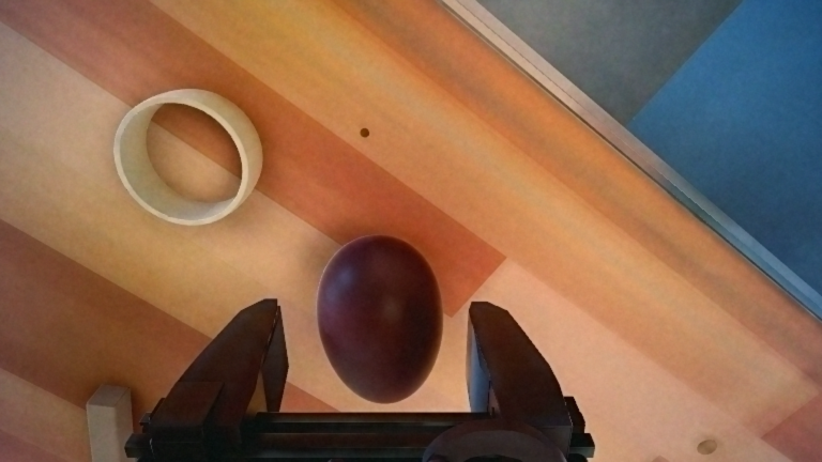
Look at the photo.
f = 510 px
how much sideways and how much vertical for the gripper to target the spot at column 794, row 367
=> Right 6.1 inches; down 1.3 inches
how much sideways and how much vertical for the gripper to target the spot at column 214, row 174
=> Left 2.1 inches; up 1.6 inches
how much sideways and how much vertical for the gripper to target the spot at column 108, row 427
=> Left 4.0 inches; down 2.0 inches
How far away does the spot at column 794, row 367 sit from the point where this was shot?
=> 7.5 inches
